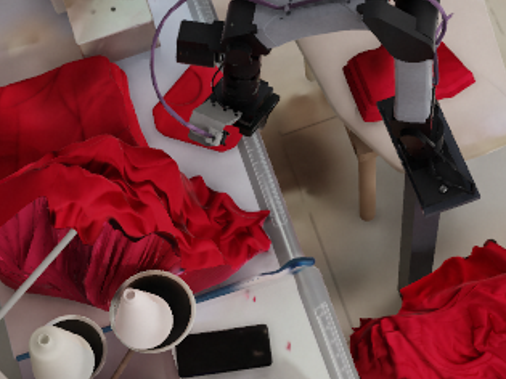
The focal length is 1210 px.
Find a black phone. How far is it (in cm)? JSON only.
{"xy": [249, 341], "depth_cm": 193.7}
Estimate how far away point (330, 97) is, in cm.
242.7
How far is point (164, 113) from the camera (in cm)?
211.2
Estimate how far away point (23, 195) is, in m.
1.804
